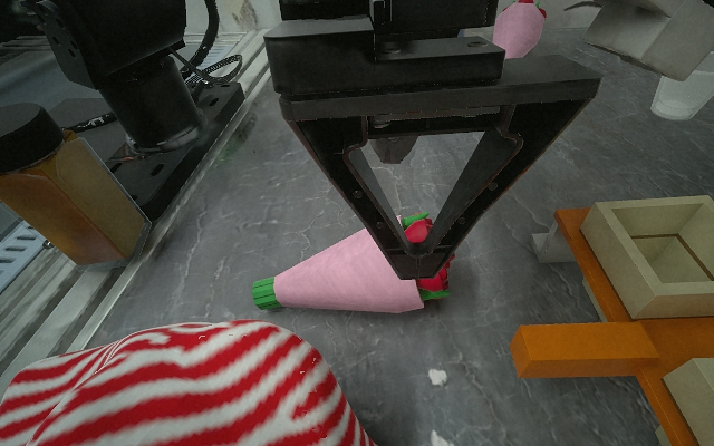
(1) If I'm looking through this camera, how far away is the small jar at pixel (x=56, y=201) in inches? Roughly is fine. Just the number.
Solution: 8
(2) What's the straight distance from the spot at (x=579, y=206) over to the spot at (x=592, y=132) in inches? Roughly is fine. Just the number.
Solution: 4
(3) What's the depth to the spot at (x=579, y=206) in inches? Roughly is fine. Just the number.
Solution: 10
